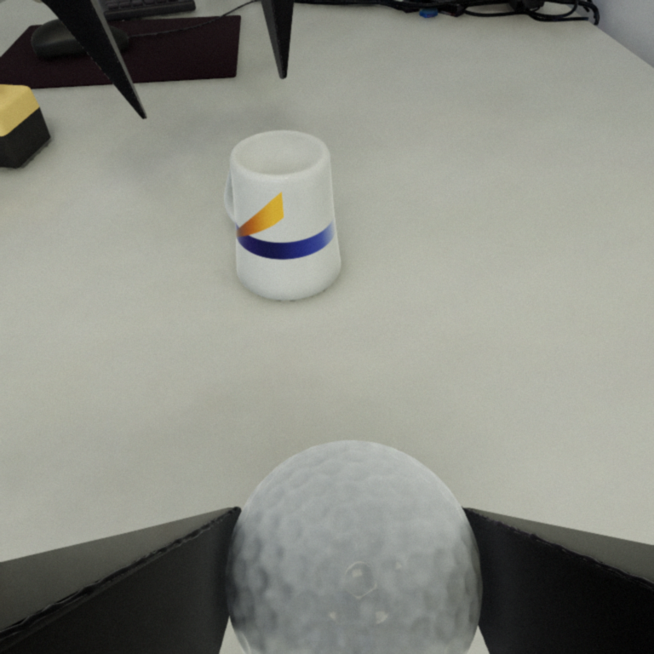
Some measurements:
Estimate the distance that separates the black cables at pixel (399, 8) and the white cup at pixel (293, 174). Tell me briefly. Around 28.0 inches, point to point.
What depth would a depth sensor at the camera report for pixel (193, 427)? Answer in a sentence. I'd estimate 12.4 inches.
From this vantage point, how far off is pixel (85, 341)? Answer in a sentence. I'd estimate 14.3 inches.
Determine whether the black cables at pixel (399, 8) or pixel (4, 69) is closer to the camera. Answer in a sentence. Pixel (4, 69) is the nearer one.
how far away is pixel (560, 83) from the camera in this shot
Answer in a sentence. Its depth is about 25.9 inches.
